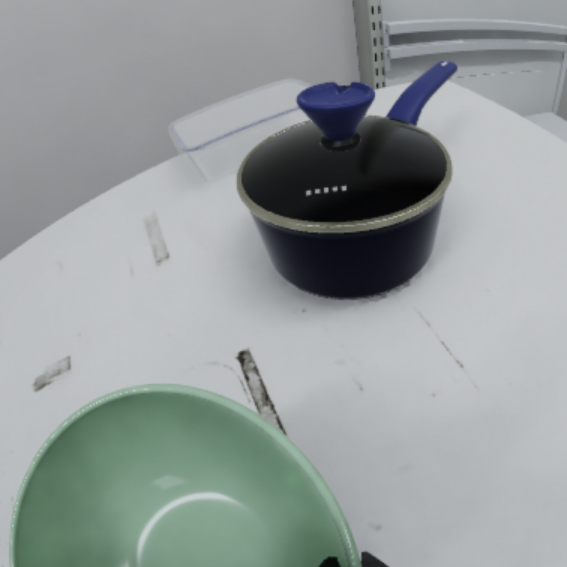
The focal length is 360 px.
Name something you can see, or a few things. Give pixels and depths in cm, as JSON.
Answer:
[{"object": "dark saucepan", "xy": [363, 269], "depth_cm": 24.6}, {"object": "glass pot lid", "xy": [410, 173], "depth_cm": 22.6}]

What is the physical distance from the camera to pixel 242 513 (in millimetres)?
127

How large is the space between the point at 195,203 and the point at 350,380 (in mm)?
292

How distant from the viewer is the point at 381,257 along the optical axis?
238 mm

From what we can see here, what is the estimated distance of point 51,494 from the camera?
4.34 inches

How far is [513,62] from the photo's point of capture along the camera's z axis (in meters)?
1.01

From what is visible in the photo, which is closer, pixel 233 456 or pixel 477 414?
pixel 233 456

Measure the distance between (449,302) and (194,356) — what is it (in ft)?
0.69

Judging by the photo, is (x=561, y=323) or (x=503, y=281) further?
(x=503, y=281)

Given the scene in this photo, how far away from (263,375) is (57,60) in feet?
3.06

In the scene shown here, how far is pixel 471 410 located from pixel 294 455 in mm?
171

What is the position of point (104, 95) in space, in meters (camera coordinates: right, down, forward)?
(-0.476, -0.497, 0.778)

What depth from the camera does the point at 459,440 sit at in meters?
0.19

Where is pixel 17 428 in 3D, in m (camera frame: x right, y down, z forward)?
(-0.273, 0.135, 0.272)

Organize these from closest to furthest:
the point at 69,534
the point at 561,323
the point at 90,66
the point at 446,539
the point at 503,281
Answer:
the point at 69,534, the point at 446,539, the point at 561,323, the point at 503,281, the point at 90,66

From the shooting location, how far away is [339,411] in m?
0.23

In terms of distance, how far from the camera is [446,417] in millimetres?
207

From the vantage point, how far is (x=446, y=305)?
262 millimetres
